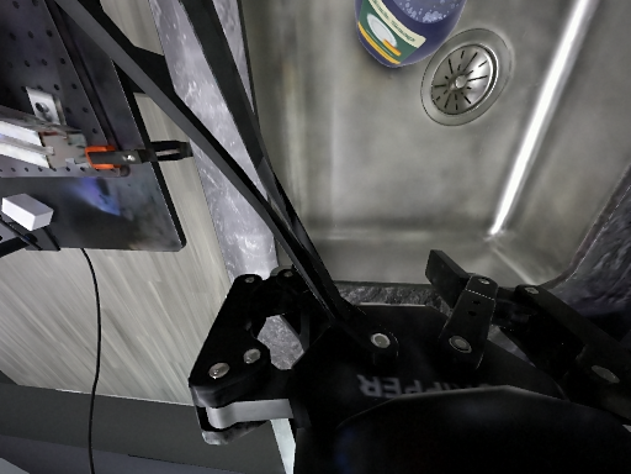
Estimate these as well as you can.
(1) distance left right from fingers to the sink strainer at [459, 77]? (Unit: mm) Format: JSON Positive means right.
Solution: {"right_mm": 163}
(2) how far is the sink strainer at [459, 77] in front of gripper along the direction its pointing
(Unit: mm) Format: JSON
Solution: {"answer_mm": 242}
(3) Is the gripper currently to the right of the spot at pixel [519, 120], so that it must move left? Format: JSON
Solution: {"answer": false}
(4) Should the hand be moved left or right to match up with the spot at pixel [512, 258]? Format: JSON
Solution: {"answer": "right"}
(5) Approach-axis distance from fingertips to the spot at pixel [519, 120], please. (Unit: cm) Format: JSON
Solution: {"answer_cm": 23.2}
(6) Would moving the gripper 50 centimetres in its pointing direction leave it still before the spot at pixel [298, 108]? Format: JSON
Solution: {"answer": false}
